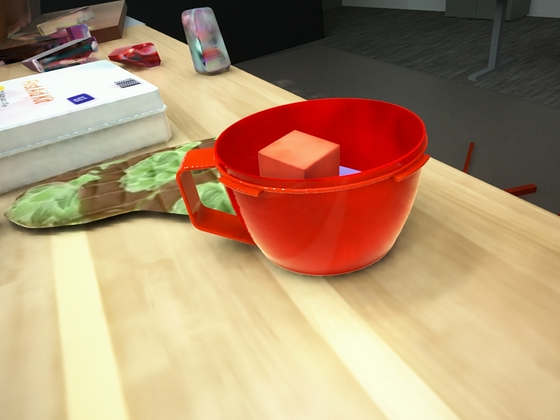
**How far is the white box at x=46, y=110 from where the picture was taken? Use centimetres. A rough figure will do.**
About 48cm

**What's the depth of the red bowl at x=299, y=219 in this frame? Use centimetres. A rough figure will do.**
About 25cm

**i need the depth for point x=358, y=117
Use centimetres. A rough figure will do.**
About 34cm

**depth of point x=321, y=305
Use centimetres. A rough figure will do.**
About 27cm

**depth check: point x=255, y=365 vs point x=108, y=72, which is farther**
Point x=108, y=72

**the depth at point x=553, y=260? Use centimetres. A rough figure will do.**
About 27cm

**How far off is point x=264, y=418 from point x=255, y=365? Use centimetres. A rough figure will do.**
About 3cm

